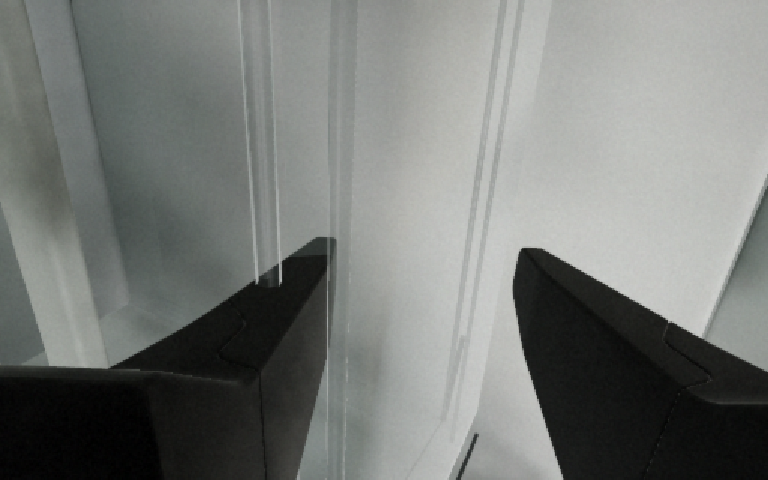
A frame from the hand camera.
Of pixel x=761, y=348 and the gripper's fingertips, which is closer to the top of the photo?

the gripper's fingertips

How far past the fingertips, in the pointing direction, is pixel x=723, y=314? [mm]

99 millimeters

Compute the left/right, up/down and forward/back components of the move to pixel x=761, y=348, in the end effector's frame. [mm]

155 millimeters right; 95 millimeters down; 91 millimeters forward

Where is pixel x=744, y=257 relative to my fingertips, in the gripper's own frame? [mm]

141 millimeters right; 54 millimeters down; 100 millimeters forward

